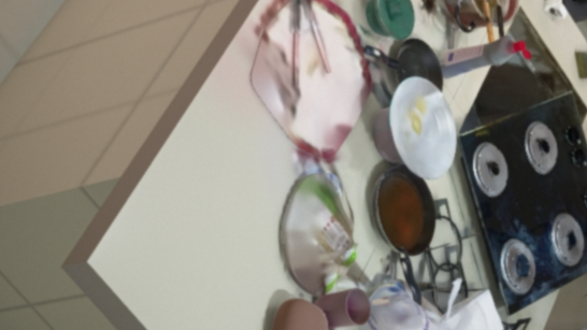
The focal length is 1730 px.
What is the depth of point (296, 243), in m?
3.752
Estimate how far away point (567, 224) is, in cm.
449.3
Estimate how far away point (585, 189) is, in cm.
461.3
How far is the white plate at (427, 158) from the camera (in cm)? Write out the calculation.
Real size ~ 24.2 cm
Edges: (423, 78), (423, 178)
Size in pixels = 178 - 78 = 100 px
Distance from the camera = focal length * real size / size in pixels = 1730 * 24.2 / 100 = 418.7 cm
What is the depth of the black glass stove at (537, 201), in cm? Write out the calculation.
Real size ~ 46.0 cm
Edges: (512, 113), (562, 285)
Size in pixels = sqrt((562 - 512)**2 + (285 - 113)**2) = 179 px
Distance from the camera = focal length * real size / size in pixels = 1730 * 46.0 / 179 = 444.6 cm
